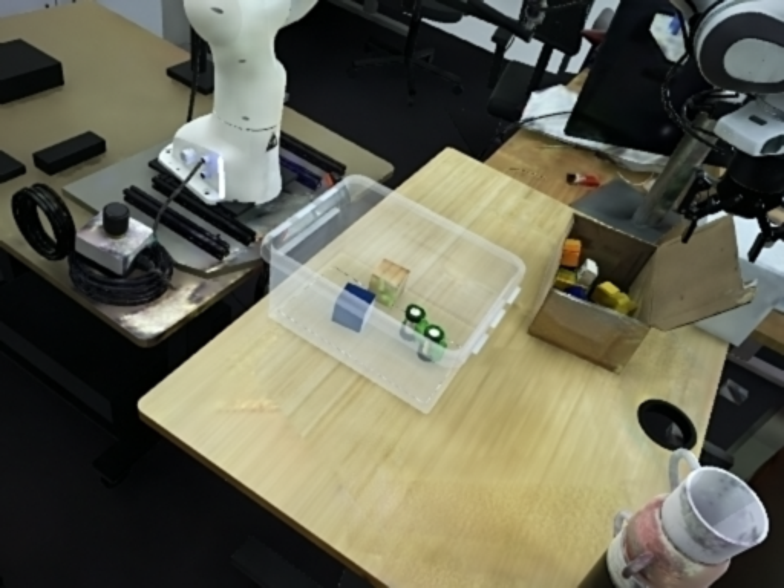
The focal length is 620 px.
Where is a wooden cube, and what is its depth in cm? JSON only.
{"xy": [386, 288], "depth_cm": 98.3}
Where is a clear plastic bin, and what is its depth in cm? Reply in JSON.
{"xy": [418, 239], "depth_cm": 98.7}
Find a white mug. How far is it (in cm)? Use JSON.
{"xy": [709, 496], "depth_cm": 57.6}
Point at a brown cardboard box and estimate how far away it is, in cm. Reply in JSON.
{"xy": [620, 259], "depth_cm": 114.6}
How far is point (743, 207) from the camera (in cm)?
83.2
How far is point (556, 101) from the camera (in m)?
1.850
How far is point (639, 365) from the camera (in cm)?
103.8
